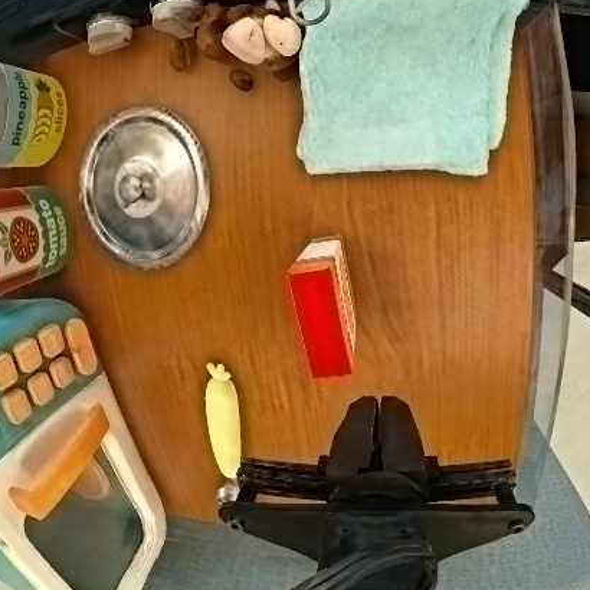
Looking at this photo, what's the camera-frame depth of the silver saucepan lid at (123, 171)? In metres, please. 0.220 m.
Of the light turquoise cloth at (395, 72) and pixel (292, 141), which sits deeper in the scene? Pixel (292, 141).
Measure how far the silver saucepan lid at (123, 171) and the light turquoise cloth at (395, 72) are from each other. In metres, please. 0.172 m.
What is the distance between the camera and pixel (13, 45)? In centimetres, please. 17.9 cm.
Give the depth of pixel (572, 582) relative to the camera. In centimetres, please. 22.5 cm.
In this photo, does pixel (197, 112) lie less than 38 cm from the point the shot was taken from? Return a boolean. True
